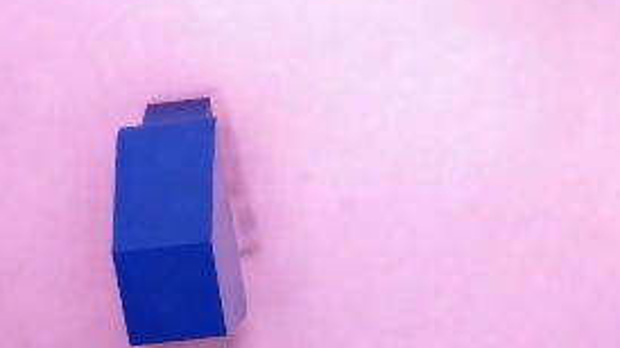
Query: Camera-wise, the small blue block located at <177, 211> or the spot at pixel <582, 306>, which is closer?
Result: small blue block located at <177, 211>
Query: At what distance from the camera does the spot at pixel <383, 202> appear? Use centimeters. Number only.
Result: 17.5
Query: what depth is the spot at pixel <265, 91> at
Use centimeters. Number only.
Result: 17.0
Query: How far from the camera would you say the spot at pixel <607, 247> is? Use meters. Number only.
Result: 0.177
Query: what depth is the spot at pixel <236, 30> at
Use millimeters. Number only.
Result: 168
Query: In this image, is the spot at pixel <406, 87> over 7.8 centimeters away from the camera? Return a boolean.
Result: true
